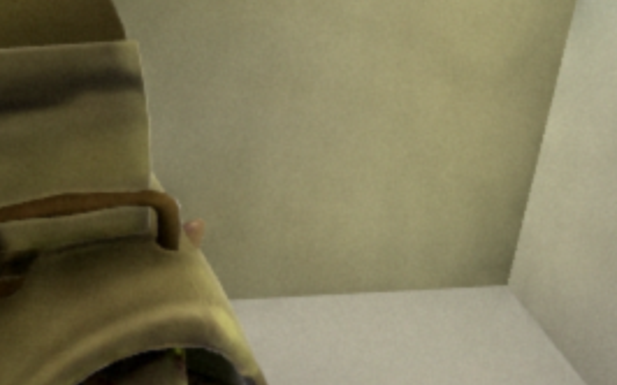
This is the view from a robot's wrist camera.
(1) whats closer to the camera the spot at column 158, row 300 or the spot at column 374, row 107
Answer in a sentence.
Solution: It looks like the spot at column 158, row 300 is nearer.
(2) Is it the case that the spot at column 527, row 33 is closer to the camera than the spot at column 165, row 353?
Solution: Nope
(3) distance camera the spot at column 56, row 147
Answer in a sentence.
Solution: It's roughly 11.3cm from the lens.
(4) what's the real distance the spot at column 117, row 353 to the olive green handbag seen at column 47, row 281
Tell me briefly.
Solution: Roughly 1.8cm.
